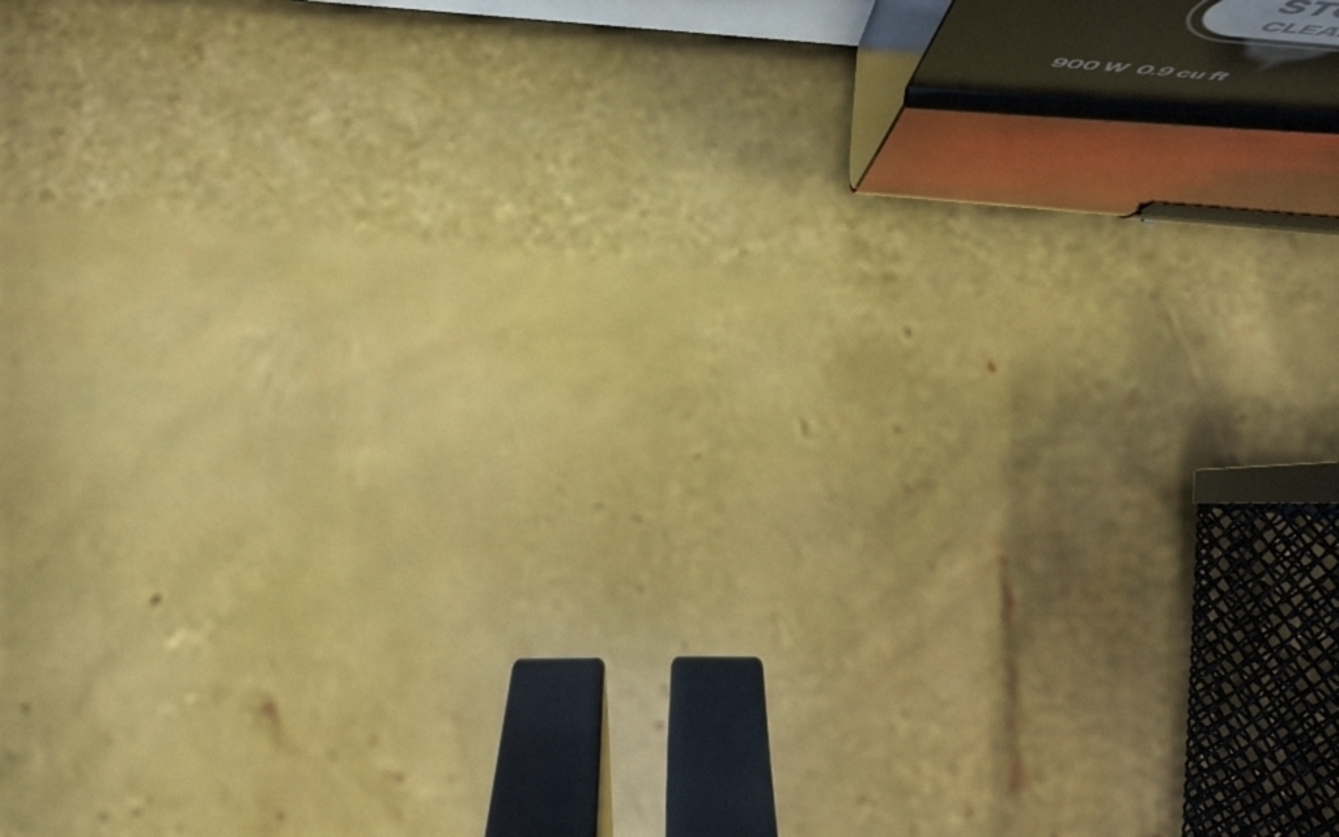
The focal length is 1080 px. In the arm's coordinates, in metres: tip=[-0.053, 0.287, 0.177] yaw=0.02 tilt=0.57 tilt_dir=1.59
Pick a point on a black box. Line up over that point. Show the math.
Black box: pixel (1231, 487)
Going straight down, the gripper lands at: (657, 617)
Offset right in the image ≈ 0.109 m
Offset up in the image ≈ 0.027 m
Image right, in the arm's axes = (cos(yaw), sin(yaw)) = (cos(0.02), sin(0.02)) = (1.000, 0.020)
Image up, in the arm's axes = (-sin(yaw), cos(yaw)) = (-0.020, 1.000)
Move = offset right × image right + offset up × image up = 0.109 × (1.000, 0.020) + 0.027 × (-0.020, 1.000) = (0.108, 0.029) m
Goal = tip + move = (-0.053, 0.287) + (0.108, 0.029) = (0.055, 0.316) m
Distance to move = √(0.108² + 0.029²) = 0.112 m
Already lined up (within 0.02 m)? 0.112 ≥ 0.02, so no
